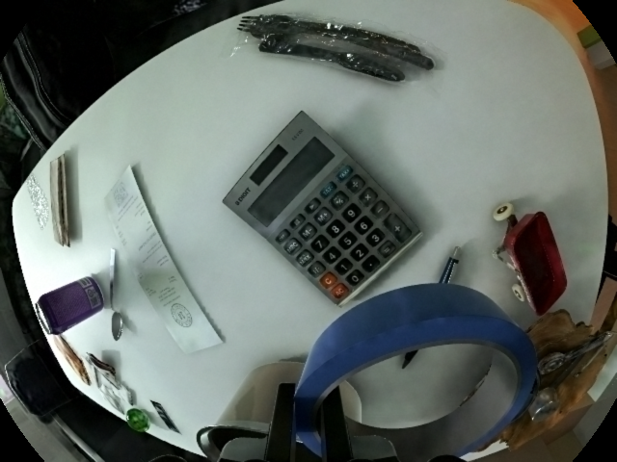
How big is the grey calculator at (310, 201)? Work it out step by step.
True span ≈ 13.9 cm
Opposite edges: (260, 154), (385, 270)
Span in the image = √((385 − 260)² + (270 − 154)²) = 171 px
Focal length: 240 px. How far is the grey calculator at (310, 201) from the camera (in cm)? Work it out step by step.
Distance from the camera = focal length × true span ÷ span in the image = 240 × 13.9 ÷ 171 = 19.5 cm
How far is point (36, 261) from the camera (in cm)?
36.6
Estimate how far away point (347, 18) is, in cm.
16.8
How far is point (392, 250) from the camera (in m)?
0.189
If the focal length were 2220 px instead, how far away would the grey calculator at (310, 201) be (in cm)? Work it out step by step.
Distance from the camera = focal length × true span ÷ span in the image = 2220 × 13.9 ÷ 171 = 180.5 cm
